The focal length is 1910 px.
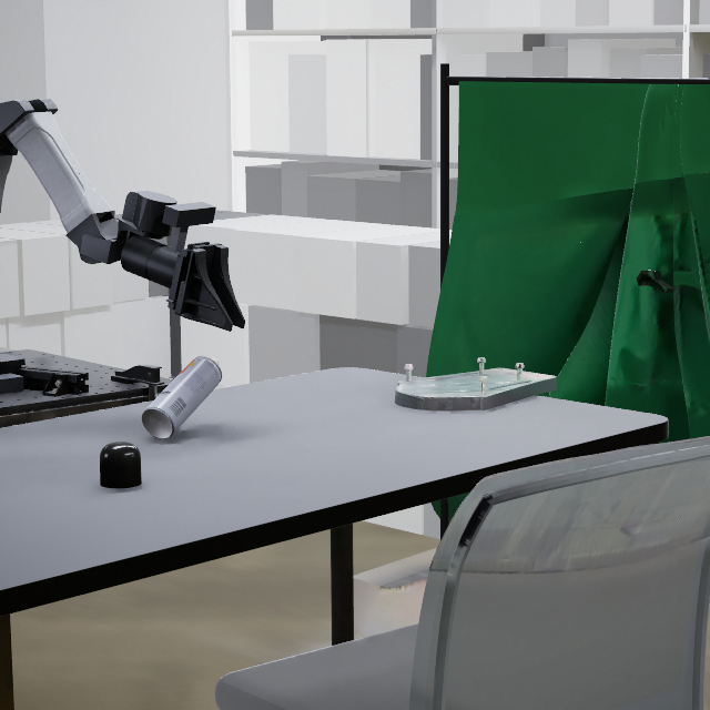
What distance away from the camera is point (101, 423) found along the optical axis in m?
2.81

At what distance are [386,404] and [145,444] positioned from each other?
0.44 meters

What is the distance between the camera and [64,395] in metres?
2.94

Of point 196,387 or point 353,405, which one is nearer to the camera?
point 196,387

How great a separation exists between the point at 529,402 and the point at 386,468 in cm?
50.8

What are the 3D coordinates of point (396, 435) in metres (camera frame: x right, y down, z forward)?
(0.059, 0.114, 2.704)

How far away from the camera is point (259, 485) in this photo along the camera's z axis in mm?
2408

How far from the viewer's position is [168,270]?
2.74 m

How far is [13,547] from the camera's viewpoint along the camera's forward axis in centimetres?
212.1

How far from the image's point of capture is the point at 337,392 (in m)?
3.04

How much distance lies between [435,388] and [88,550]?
0.95 metres

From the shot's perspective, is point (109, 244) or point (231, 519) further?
point (109, 244)

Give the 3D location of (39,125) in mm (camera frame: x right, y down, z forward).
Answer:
(-464, -337, 2807)

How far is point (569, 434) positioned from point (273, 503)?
56.3 cm

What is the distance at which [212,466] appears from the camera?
2.52 meters

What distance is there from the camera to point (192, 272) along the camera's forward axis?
8.902 ft

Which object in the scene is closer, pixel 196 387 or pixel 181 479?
pixel 181 479
